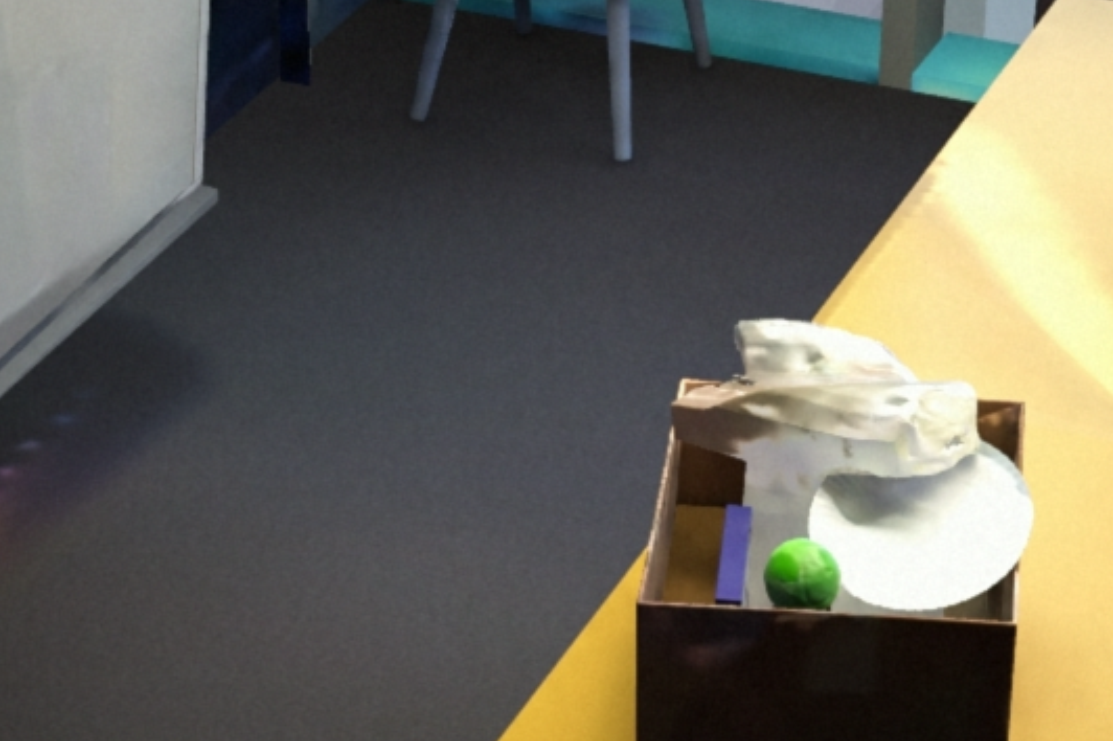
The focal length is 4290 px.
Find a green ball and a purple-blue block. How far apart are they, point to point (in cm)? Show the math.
Green ball: pixel (808, 572), depth ≈ 429.4 cm
Purple-blue block: pixel (729, 568), depth ≈ 433.4 cm
Offset in the image plane ≈ 7.9 cm
Depth offset = 433.4 - 429.4 = 4.0 cm
Straight-line distance = √(offset in the image plane² + depth offset²) = √(7.9² + 4.0²) = 8.9 cm
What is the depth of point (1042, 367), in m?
5.300
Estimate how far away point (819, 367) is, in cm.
460.2
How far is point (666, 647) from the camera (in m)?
4.292
